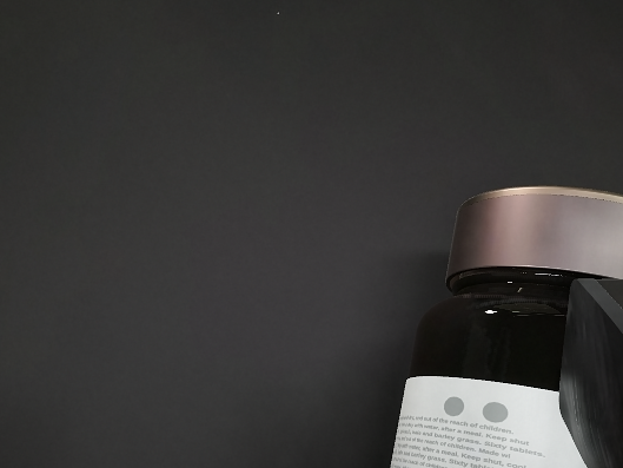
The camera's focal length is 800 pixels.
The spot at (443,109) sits 23.1 centimeters from the camera.
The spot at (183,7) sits 24.2 centimeters from the camera.
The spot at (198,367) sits 21.2 centimeters from the camera.
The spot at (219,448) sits 20.6 centimeters from the camera.
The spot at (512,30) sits 23.8 centimeters from the camera.
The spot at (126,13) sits 24.2 centimeters from the camera.
